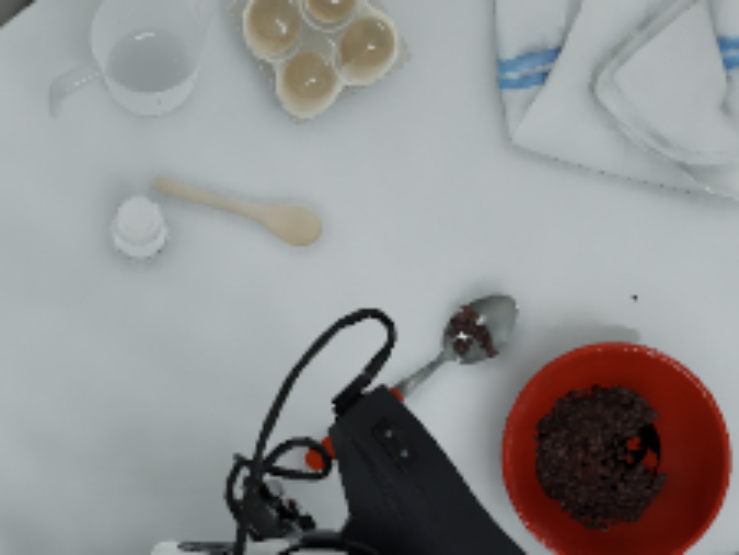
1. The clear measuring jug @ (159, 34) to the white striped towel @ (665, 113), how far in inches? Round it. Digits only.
15
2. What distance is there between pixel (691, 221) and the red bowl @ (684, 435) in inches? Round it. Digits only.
6
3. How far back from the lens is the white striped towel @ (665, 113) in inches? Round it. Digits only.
42
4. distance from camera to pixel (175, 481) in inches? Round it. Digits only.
40
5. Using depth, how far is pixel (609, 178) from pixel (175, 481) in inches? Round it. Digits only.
16
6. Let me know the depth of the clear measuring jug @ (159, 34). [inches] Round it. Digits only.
41
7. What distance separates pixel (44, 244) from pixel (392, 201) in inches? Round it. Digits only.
10
